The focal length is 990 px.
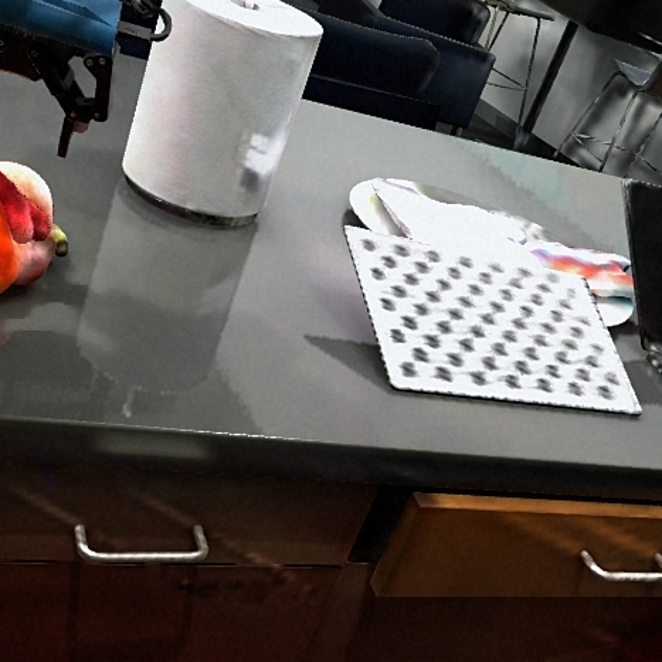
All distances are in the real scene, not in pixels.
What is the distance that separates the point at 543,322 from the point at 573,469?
20.5 cm

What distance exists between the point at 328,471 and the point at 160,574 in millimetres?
172

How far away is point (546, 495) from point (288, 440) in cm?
42.4

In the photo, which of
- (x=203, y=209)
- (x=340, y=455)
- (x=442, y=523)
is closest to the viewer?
(x=340, y=455)

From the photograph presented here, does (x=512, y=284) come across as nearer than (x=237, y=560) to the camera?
No

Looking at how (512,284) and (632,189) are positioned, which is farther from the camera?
(632,189)

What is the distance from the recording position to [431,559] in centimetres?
87.6

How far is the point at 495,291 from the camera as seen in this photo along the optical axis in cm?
105.4

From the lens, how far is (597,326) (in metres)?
1.092

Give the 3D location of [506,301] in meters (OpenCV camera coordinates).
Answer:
(0.187, -0.032, 1.051)

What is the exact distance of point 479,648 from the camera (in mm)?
1033

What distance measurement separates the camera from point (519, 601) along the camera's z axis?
100.9cm

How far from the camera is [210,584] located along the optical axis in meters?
0.861

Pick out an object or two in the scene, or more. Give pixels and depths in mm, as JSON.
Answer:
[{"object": "white paper towel roll", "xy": [233, 75], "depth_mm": 990}, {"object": "dotted white board", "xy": [552, 329], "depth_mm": 1053}]

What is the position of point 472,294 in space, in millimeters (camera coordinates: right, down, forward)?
(148, -38, 1033)

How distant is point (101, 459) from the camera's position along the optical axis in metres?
0.723

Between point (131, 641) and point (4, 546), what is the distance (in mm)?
166

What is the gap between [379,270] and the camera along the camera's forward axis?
993mm
